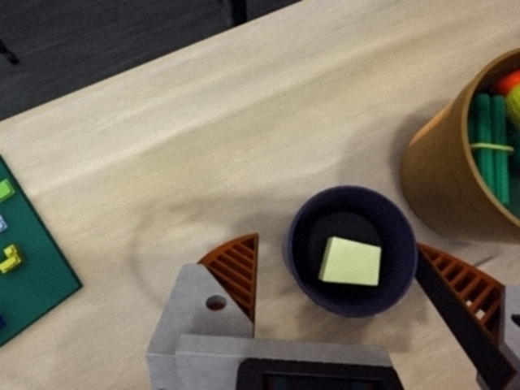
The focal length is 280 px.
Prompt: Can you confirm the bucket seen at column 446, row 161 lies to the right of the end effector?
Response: yes

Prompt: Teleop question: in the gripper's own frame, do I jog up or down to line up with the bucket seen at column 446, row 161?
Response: up

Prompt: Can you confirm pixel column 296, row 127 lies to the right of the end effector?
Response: no

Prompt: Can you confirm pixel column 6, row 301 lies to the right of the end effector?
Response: no

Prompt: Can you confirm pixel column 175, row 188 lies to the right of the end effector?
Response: no

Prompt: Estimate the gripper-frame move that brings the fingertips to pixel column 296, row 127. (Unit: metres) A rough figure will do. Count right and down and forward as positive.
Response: [-0.02, -0.07, 0.11]

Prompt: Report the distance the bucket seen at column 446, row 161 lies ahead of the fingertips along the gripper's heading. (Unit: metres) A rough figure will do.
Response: 0.02

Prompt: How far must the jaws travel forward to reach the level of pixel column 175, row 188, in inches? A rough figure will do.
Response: 3

